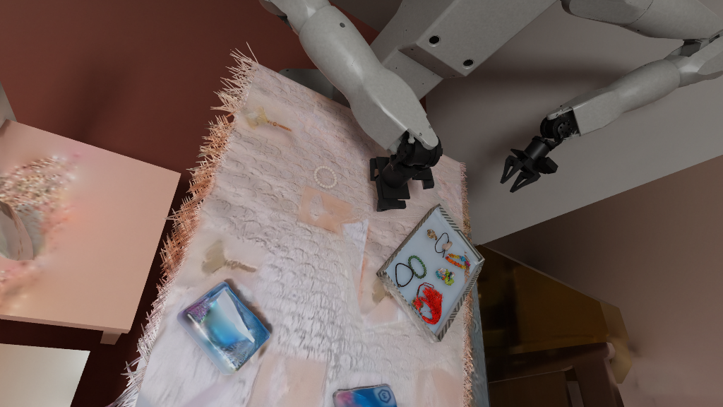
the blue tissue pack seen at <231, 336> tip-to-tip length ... 134 millimeters
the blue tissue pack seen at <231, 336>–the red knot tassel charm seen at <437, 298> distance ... 551 millimeters
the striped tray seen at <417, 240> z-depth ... 1039 millimeters
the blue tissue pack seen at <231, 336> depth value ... 620 millimeters
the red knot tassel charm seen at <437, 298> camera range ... 976 millimeters
